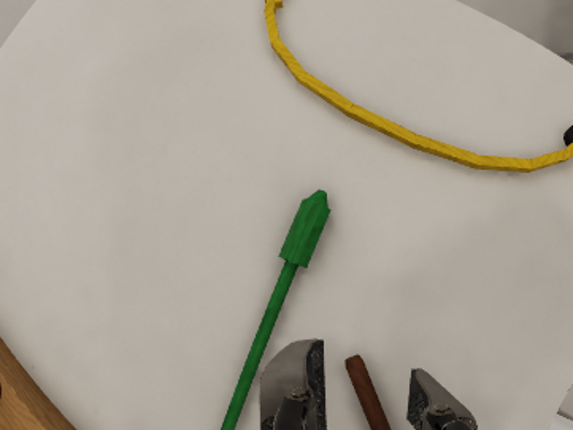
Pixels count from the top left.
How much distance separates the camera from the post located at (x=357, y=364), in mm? around 210 millimeters
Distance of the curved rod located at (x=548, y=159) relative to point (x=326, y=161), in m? around 0.145 meters
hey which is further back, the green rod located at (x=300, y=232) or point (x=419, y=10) point (x=419, y=10)
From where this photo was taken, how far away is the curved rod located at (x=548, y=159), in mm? around 221 millimeters
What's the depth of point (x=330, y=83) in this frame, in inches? around 10.4 inches
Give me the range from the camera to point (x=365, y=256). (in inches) around 9.2 inches
